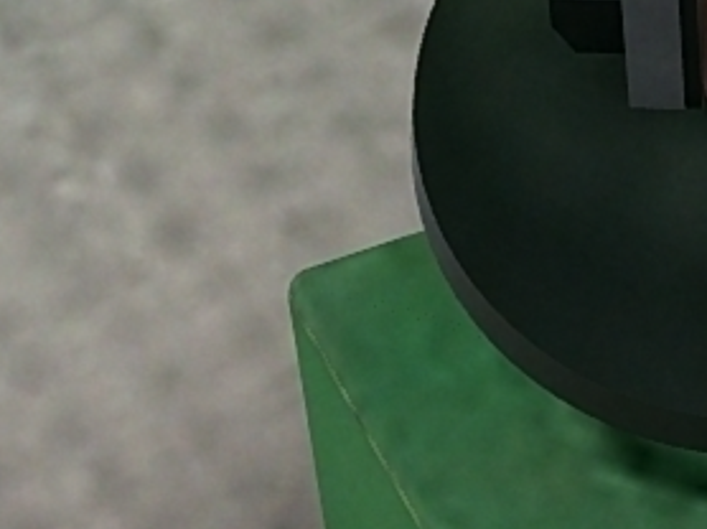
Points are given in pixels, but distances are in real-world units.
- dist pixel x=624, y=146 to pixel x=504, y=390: 48 mm
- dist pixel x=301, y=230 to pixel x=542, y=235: 126 mm
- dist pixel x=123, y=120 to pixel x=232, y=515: 51 mm
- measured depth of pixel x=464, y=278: 546 mm
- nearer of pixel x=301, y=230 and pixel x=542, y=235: pixel x=542, y=235
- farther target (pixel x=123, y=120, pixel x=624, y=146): pixel x=123, y=120
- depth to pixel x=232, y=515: 651 mm
